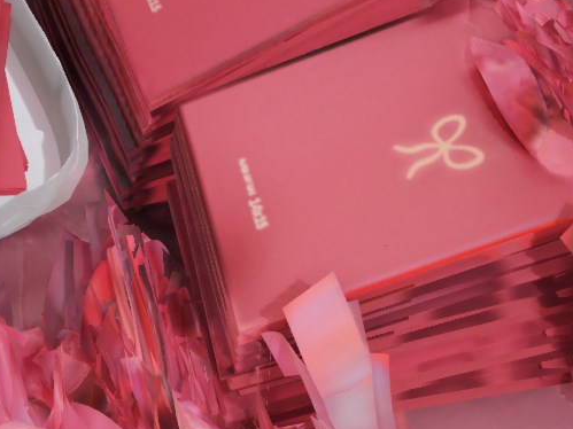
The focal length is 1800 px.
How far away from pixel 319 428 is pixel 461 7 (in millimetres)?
190

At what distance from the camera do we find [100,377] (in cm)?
69.0

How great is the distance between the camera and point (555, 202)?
0.672 m

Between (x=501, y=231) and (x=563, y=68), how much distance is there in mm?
93

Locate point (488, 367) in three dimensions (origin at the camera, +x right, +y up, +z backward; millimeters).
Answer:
(80, -61, -712)

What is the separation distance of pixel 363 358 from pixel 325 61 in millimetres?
150

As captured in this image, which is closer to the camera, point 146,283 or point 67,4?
point 146,283

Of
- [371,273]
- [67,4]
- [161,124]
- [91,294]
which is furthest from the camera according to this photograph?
[67,4]

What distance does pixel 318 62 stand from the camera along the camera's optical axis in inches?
29.42

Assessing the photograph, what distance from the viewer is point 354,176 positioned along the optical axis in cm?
69.8

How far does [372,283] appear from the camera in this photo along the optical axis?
2.161 ft

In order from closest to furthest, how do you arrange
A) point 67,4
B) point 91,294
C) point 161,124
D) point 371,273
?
1. point 371,273
2. point 91,294
3. point 161,124
4. point 67,4

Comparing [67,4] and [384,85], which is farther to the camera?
[67,4]

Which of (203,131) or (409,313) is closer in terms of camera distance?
(409,313)

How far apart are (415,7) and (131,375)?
0.219 m

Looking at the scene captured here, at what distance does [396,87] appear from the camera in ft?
2.392

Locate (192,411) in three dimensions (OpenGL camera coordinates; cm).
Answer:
(-3.6, -7.6, -69.6)

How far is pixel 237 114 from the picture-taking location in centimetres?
73.4

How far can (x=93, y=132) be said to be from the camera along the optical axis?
824mm

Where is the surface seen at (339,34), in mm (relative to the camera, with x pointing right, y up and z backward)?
(23, 77, -771)

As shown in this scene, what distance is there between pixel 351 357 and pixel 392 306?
2.9 centimetres

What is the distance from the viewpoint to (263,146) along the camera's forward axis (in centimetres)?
71.8
